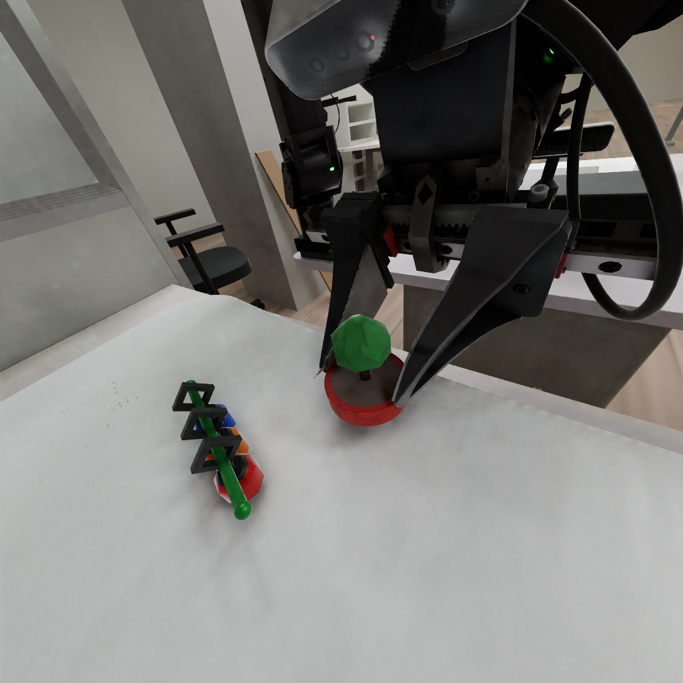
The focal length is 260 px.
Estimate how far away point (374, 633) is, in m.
0.07
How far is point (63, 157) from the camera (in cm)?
33.8
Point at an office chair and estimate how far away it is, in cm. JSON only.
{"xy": [206, 265], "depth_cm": 133.7}
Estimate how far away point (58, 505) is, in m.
0.12
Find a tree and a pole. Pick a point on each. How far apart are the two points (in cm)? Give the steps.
Tree: at (365, 359), depth ≈ 9.3 cm
Pole: at (228, 479), depth ≈ 8.8 cm
Offset across the image ≈ 6.2 cm
Depth offset = 9.3 - 8.8 = 0.5 cm
Total distance = √(offset across the image² + depth offset²) = √(6.2² + 0.5²) = 6.2 cm
